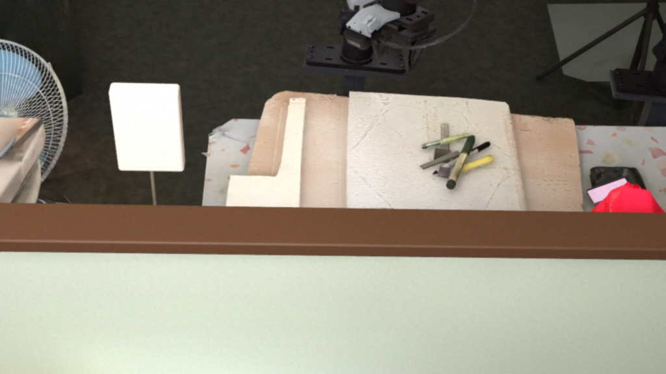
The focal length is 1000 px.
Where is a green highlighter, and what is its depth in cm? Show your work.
Position in the image: (439, 142)
Edges: (421, 147), (469, 134)
Size in pixels = sqrt((469 - 421)**2 + (147 - 134)**2) = 50 px
Real size ~ 8.6 cm
Distance from the camera = focal length * real size / size in pixels = 1000 * 8.6 / 50 = 172.0 cm
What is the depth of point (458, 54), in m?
3.200
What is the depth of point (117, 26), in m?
3.223
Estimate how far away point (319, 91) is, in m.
3.022
